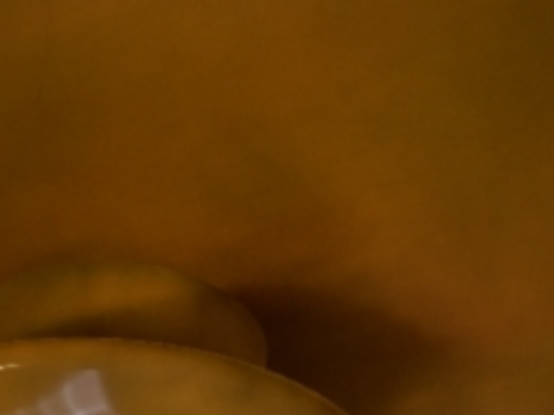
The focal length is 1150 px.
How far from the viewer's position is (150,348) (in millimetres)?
76

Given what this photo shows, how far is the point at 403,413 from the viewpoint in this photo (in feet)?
0.36

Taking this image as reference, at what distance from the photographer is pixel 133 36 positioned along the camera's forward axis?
7.4 centimetres

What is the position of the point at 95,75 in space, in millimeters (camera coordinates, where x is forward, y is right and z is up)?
(77, -12, 9)

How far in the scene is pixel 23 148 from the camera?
0.08m

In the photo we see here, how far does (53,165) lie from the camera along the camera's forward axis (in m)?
0.08

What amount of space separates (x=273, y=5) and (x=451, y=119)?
0.02 metres

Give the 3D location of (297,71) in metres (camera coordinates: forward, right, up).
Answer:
(0.077, 0.001, 0.009)

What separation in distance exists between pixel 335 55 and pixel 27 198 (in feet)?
0.09

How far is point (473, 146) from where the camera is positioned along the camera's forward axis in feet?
0.27

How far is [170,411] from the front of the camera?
2.99 inches

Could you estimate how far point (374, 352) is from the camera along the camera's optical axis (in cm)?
10.3

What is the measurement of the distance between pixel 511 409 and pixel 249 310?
0.097ft

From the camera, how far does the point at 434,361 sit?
0.341 ft

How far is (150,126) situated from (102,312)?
1.7 cm

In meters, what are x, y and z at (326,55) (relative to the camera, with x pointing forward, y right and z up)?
(0.076, 0.003, 0.010)
